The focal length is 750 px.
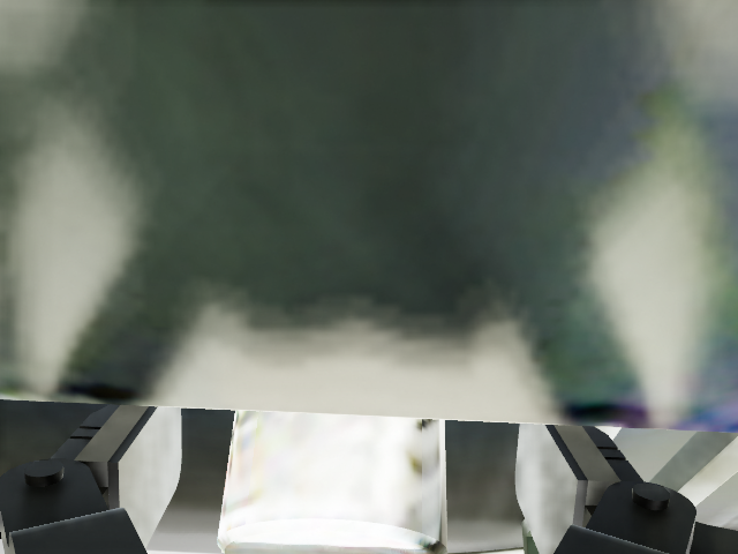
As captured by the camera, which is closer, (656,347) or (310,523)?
(656,347)

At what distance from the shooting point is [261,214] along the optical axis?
51 mm

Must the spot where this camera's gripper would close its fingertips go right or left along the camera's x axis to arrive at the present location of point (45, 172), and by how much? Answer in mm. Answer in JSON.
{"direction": "left", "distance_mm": 17}

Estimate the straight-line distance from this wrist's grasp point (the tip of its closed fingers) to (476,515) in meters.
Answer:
0.524

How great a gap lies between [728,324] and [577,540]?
0.116 feet

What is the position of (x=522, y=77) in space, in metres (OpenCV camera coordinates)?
(0.008, -0.011, 0.040)

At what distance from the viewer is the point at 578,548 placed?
0.083m

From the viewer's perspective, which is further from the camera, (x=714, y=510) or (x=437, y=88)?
(x=714, y=510)

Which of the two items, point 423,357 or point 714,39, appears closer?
point 714,39

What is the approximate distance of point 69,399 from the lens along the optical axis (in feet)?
0.257

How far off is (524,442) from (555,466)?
2.2 cm

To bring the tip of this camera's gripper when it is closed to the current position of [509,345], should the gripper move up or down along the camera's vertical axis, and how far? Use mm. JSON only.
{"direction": "up", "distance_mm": 25}

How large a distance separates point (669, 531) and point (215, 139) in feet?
0.269

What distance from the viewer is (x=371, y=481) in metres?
0.130

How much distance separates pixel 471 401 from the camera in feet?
0.247

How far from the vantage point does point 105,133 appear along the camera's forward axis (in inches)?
1.76

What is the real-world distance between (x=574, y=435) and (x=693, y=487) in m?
0.207

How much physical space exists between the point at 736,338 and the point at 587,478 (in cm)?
5.5

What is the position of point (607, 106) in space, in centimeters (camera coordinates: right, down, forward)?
(1.3, -0.9, 4.2)

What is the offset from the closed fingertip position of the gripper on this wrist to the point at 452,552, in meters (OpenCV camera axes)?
(0.087, 0.243, 0.597)

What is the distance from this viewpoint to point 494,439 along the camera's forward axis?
489 mm

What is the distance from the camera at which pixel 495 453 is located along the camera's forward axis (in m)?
0.510

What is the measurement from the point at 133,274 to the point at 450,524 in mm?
650

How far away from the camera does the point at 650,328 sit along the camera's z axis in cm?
6.2

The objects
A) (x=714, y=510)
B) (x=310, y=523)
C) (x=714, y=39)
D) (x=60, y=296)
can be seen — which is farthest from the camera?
(x=714, y=510)

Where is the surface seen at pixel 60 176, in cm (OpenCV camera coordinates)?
(-2.0, -0.6, 4.8)

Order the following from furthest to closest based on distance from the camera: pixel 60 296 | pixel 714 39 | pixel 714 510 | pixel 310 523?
pixel 714 510, pixel 310 523, pixel 60 296, pixel 714 39
